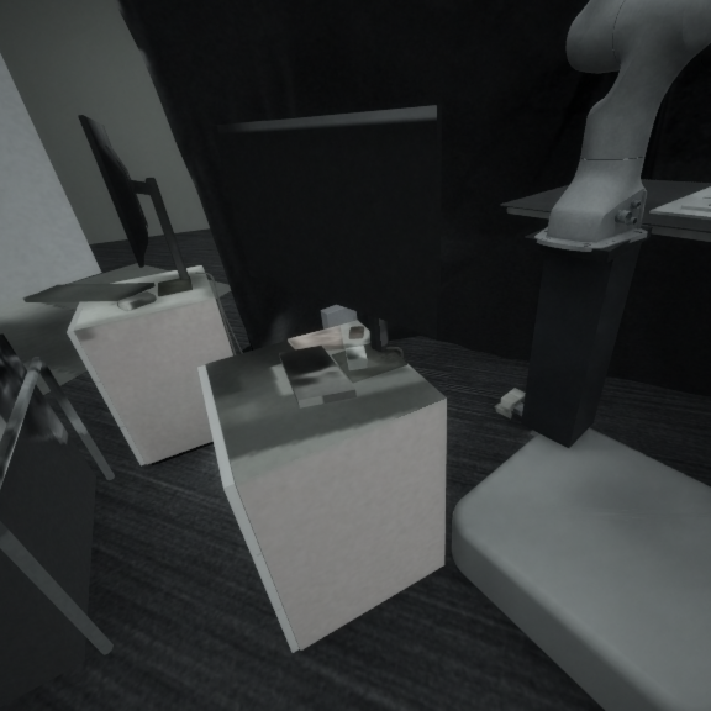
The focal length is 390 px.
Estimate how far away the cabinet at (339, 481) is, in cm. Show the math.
True size ~ 39.8 cm
Endpoints: (233, 512), (446, 451)
Size in the image = sqrt((446 - 233)**2 + (512 - 451)**2) = 222 px
Distance from the camera = focal length * true size / size in the image = 390 * 39.8 / 222 = 69.9 cm
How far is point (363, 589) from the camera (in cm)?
86.0
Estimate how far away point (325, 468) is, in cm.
64.8
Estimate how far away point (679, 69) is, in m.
0.627
